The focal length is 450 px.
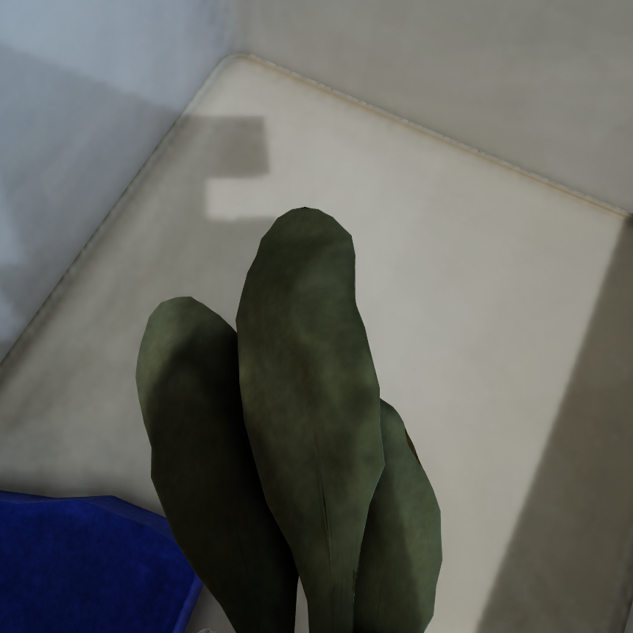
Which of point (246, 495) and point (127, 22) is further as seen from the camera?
point (127, 22)

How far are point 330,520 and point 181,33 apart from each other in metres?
0.22

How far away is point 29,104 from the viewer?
6.19 inches

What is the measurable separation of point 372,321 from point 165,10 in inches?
6.33

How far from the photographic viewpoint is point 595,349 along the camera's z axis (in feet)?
0.67

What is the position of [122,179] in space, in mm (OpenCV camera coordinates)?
(-92, -65, 216)

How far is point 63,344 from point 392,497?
0.17 meters

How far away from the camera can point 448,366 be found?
20.0 cm

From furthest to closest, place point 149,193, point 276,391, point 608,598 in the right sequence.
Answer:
point 149,193 → point 608,598 → point 276,391

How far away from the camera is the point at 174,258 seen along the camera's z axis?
0.704 ft

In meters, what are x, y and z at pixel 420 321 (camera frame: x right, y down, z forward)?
(0.048, 0.003, 0.207)

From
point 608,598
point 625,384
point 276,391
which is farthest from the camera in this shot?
point 625,384

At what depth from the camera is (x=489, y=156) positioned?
0.759ft

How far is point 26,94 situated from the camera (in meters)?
0.15

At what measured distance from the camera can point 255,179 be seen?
22.9 cm

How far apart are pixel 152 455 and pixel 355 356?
0.05 metres

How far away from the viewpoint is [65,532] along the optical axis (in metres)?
0.15

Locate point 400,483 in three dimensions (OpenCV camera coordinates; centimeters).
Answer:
(1.7, 3.5, 9.2)

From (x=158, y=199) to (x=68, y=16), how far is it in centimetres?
8.1

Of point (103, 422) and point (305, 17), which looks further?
point (305, 17)

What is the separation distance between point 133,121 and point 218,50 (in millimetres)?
70

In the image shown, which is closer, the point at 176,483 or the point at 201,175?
the point at 176,483

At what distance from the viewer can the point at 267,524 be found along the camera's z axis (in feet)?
0.27
